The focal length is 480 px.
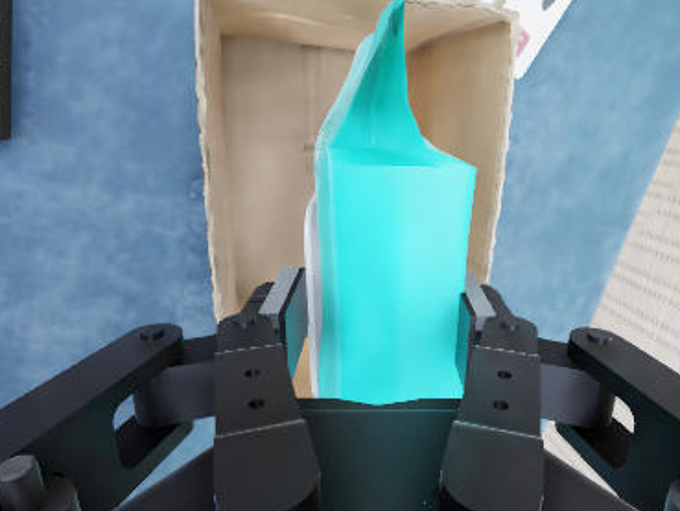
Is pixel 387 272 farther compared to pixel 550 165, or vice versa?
pixel 550 165

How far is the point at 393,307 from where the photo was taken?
134 millimetres

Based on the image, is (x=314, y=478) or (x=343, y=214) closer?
(x=314, y=478)

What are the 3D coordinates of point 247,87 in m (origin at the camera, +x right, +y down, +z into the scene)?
(-0.060, -0.111, 0.331)

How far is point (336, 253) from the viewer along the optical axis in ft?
0.43

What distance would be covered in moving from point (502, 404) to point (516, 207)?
0.36 metres

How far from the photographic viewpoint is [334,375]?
0.15 meters

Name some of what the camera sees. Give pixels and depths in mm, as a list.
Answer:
- turquoise pouch [398,285]: 131 mm

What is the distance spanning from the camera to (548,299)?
1.434 feet

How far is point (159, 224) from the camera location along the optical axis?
35.2cm

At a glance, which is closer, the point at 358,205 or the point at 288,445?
the point at 288,445

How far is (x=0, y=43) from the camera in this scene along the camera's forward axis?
0.954 ft

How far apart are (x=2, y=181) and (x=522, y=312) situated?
1.333 ft

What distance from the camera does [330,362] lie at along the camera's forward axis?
149 mm

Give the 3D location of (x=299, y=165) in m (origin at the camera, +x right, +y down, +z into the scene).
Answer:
(-0.028, -0.064, 0.352)

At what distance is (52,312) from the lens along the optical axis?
1.174ft

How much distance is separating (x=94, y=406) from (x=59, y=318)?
1.026ft

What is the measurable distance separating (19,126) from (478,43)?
0.28m
